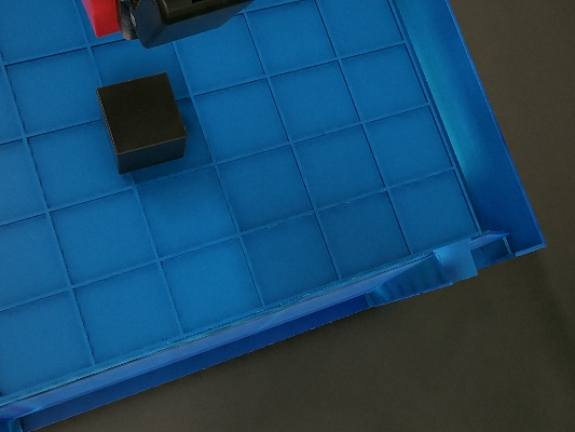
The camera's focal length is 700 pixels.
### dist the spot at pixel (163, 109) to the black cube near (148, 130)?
Just about 1.3 cm.

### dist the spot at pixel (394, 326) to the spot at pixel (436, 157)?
Just about 17.5 cm.

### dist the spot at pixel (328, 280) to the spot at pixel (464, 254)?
Just about 8.1 cm.

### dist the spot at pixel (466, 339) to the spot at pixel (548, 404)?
Just about 8.3 cm.

